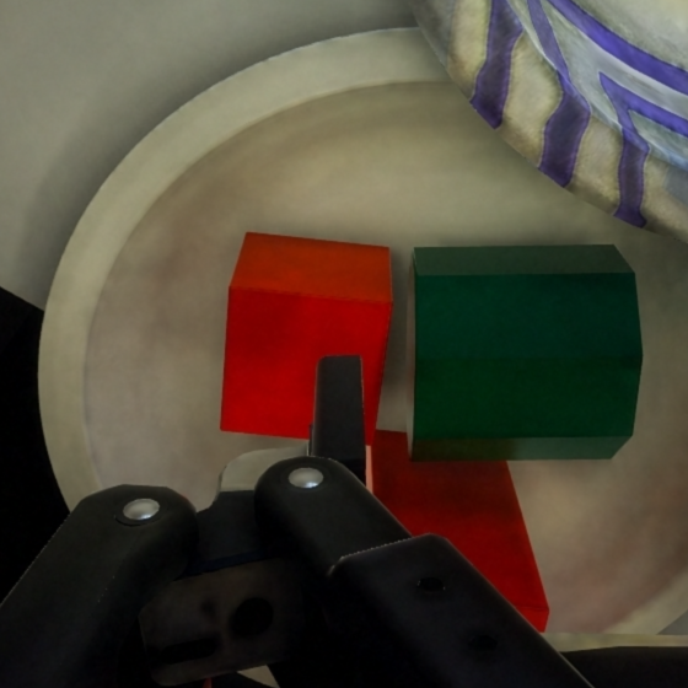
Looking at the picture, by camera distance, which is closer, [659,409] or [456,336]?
[456,336]

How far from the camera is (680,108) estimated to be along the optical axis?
18.2 centimetres

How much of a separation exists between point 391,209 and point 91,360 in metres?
0.066

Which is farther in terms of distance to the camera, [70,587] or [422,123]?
[422,123]

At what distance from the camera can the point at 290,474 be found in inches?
4.77

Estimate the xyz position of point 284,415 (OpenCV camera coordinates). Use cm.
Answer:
(-1.1, 1.3, 19.2)

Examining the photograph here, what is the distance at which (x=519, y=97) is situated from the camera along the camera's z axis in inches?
6.41

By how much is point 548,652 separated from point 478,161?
0.132m

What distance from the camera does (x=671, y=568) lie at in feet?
0.741

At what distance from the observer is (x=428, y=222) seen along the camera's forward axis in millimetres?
208

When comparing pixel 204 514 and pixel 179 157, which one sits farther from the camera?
pixel 179 157

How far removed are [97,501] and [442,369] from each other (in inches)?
3.00

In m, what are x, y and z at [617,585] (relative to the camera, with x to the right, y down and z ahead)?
(0.061, 0.054, 0.232)

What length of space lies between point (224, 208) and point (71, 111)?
0.112 ft

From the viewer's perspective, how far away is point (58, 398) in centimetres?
20.8

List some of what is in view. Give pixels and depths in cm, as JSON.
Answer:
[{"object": "dark green block", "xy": [539, 382], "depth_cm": 17.9}]

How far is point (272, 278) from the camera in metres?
0.187

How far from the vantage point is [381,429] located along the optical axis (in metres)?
0.226
